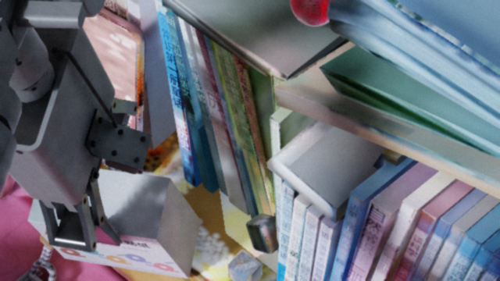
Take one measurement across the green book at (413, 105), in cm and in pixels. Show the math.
Real span ≈ 2.7 cm
Edge pixels: (404, 121), (425, 85)
Span in the image = √((425 − 404)² + (121 − 85)²) = 42 px
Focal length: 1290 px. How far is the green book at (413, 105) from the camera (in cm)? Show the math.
Depth = focal length × real span / span in the image = 1290 × 2.7 / 42 = 82.9 cm
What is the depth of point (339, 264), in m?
0.922
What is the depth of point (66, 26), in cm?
66.6
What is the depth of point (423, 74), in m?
0.849
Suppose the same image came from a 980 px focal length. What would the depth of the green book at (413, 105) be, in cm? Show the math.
Depth = focal length × real span / span in the image = 980 × 2.7 / 42 = 63.0 cm
